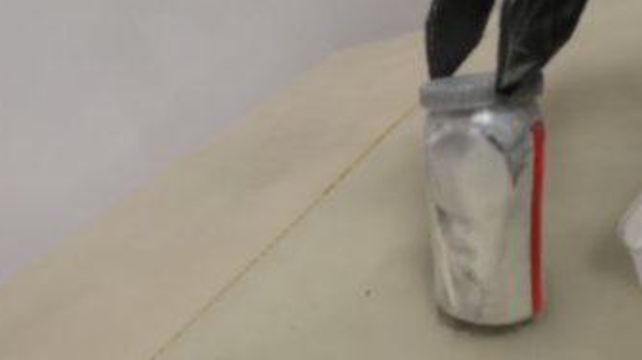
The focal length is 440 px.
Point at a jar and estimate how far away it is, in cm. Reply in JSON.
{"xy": [471, 223], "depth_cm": 19.0}
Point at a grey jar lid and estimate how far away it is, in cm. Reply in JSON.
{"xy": [475, 84], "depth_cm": 17.0}
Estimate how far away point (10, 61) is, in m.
0.582
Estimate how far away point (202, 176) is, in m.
0.609
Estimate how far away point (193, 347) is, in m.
0.303
